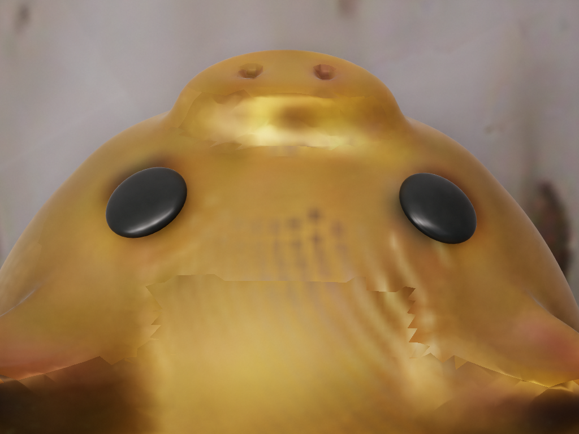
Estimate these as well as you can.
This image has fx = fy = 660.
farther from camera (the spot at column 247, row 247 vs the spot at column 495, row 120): the spot at column 495, row 120
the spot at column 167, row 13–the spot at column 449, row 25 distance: 79 mm
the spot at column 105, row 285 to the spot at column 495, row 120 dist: 139 mm
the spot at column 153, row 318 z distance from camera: 90 mm
